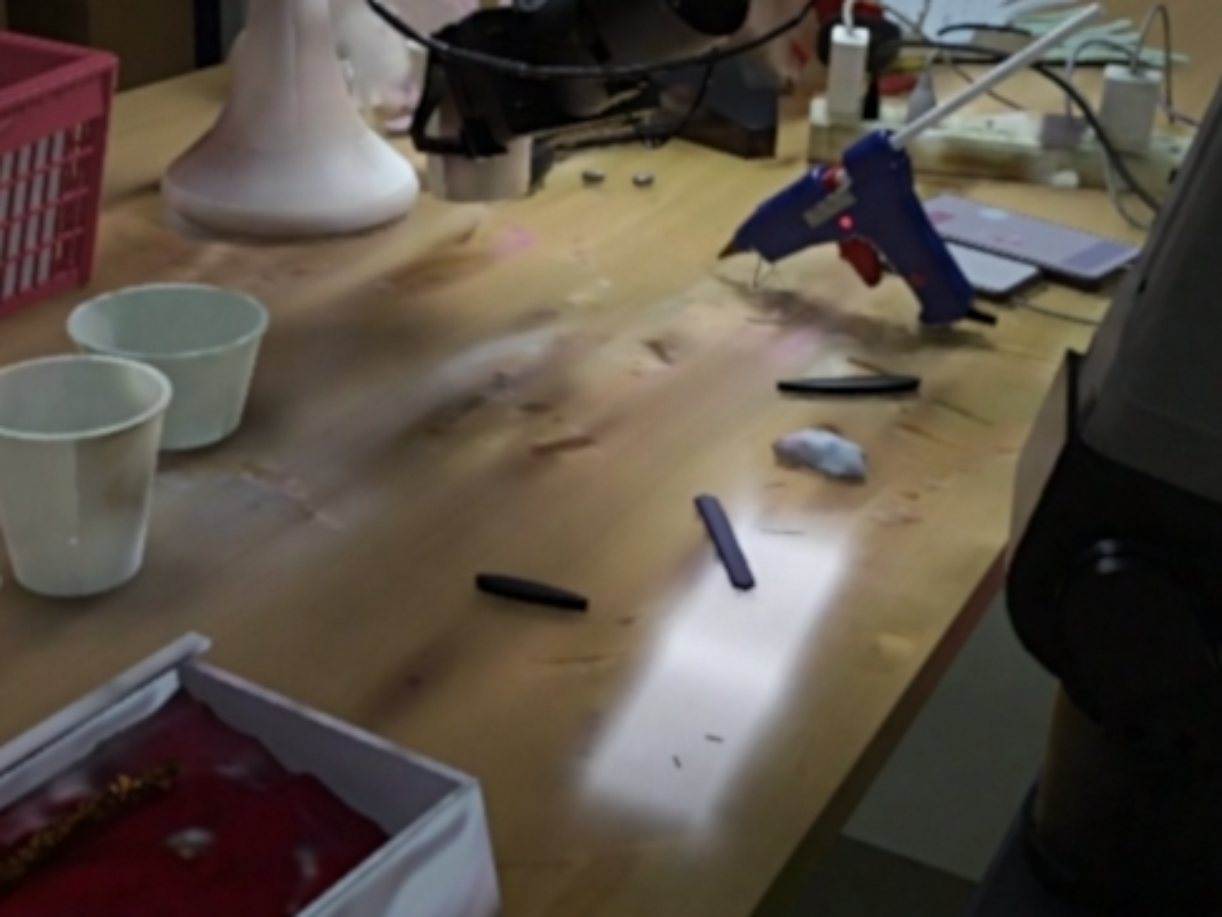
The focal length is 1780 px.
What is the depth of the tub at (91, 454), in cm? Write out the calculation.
Physical size ~ 9.1 cm
Edge pixels: (52, 358), (125, 580)
Size in the image = sqrt((125 - 52)**2 + (580 - 358)**2) = 234 px
Depth = focal length * physical size / size in the image = 1780 * 9.1 / 234 = 69.2 cm
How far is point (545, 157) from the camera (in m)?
1.157
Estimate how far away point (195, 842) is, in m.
0.473
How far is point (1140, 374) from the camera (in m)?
0.448
